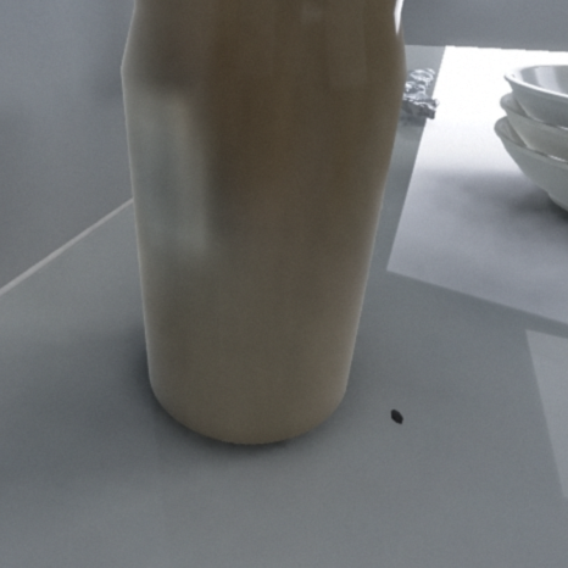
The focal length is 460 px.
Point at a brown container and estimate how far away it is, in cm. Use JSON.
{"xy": [249, 194], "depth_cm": 7.8}
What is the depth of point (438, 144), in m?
0.343
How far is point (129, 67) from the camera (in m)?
0.082
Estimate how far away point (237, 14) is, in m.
0.068
